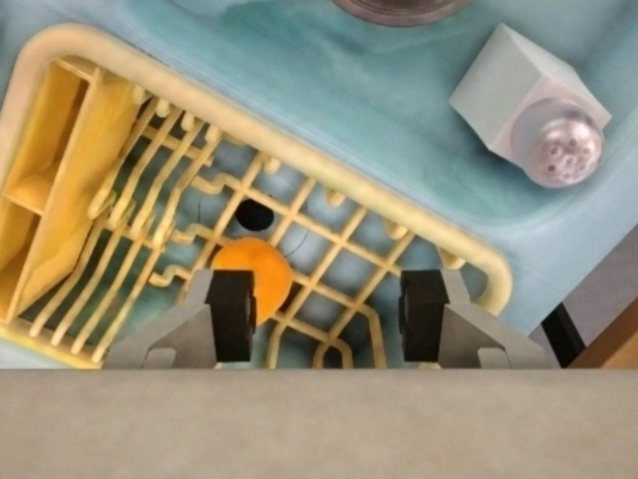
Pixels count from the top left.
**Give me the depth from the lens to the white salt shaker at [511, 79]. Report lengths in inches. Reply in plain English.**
From where the picture was taken, the white salt shaker at [511, 79] is about 8 inches away.

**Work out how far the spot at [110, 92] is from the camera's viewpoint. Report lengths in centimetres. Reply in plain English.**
In camera coordinates, the spot at [110, 92] has a depth of 20 centimetres.

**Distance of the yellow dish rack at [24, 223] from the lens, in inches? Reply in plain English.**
The yellow dish rack at [24, 223] sits 10 inches from the camera.

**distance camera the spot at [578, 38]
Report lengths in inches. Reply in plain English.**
Along the camera's viewing axis, the spot at [578, 38] is 9 inches out.

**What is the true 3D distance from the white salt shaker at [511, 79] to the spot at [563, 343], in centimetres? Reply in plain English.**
The segment joining the white salt shaker at [511, 79] and the spot at [563, 343] has a length of 82 centimetres.

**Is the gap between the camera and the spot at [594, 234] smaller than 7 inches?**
No

